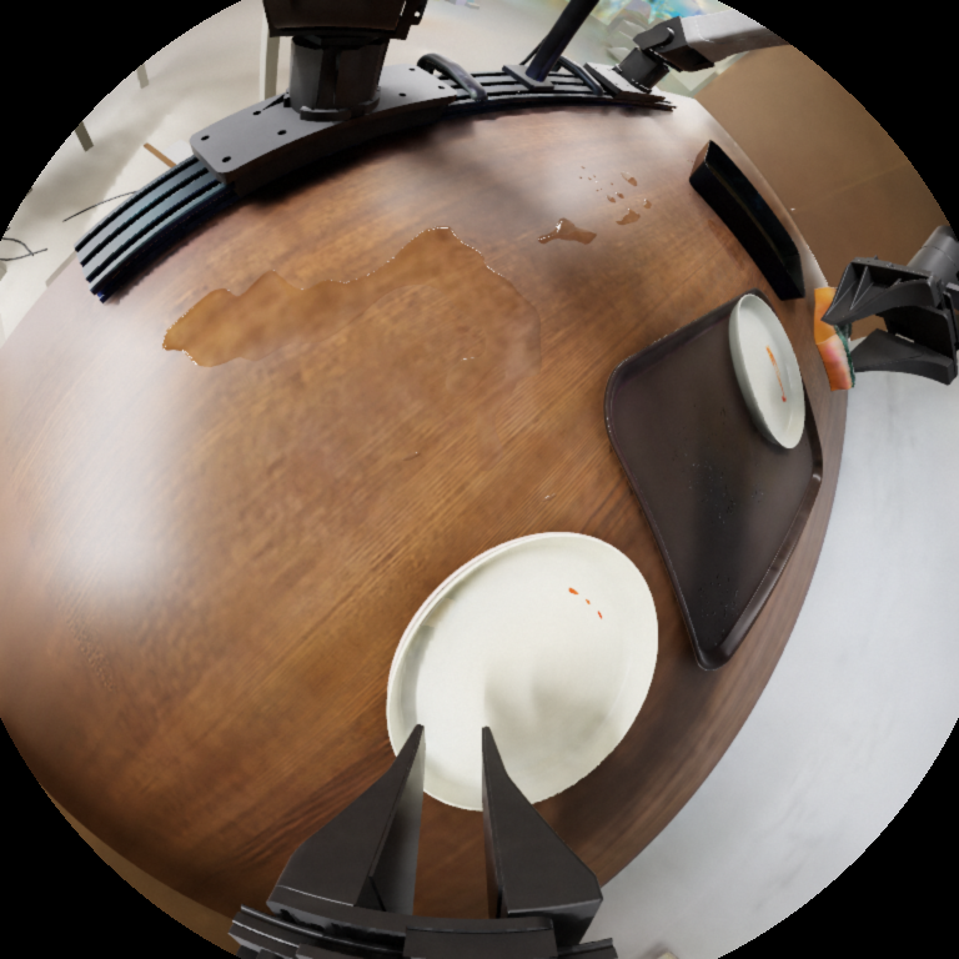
(1) how far do I still have to push forward to be even with the large dark brown tray @ (x=682, y=387)
Solution: approx. 155 mm
(2) Lining up with the large dark brown tray @ (x=682, y=387) — what's the left/right and up/down move for the gripper?
Solution: 182 mm to the right, 178 mm up
(3) Out of the spot at (x=396, y=362) and the spot at (x=191, y=684), which is closer to the end effector?
Solution: the spot at (x=191, y=684)
(4) how much do we shift the wrist sideways to center the fingers on the spot at (x=365, y=406)
Solution: 51 mm to the left
